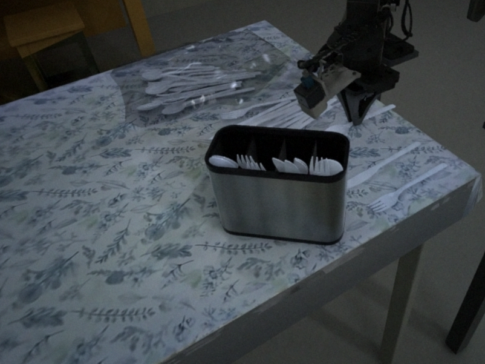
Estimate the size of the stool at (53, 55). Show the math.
True size ≈ 36.8 cm
Edge pixels: (38, 8), (62, 81)
Size in the image = √((62 − 38)² + (81 − 8)²) = 77 px
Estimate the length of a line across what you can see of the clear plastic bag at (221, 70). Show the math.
True size ≈ 35.3 cm
Edge pixels: (122, 96), (286, 54)
Size in the image = √((286 − 122)² + (96 − 54)²) = 169 px
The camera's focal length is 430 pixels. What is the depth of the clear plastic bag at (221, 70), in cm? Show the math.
Distance from the camera = focal length × true size ÷ size in the image = 430 × 35.3 ÷ 169 = 89.8 cm
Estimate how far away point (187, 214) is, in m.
0.64
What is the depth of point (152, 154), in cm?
74.2
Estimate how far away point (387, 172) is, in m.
0.68
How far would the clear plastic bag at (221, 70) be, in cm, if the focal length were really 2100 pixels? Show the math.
Distance from the camera = focal length × true size ÷ size in the image = 2100 × 35.3 ÷ 169 = 438.6 cm
